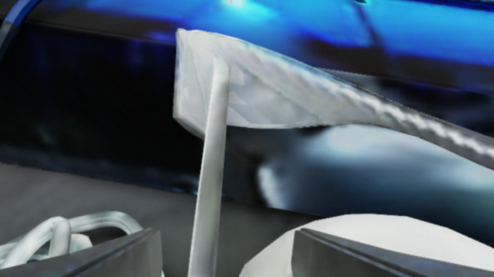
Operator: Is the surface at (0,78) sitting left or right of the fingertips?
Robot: Left.
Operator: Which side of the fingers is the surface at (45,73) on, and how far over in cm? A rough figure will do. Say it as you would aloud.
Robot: Left by eight centimetres.
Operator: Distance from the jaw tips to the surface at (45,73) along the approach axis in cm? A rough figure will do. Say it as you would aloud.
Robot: Ten centimetres.
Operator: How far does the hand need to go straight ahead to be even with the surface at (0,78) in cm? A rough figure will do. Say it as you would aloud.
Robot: Ten centimetres.
